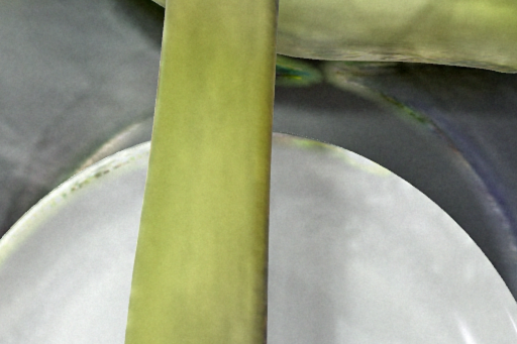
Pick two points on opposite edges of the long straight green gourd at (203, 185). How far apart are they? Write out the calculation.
Physical size ≈ 2.7 cm
Edges: (145, 184), (270, 188)
Size in pixels = sqrt((270 - 145)^2 + (188 - 184)^2) = 125 px
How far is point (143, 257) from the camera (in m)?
0.094
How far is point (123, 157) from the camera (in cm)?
16.6
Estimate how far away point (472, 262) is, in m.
0.164
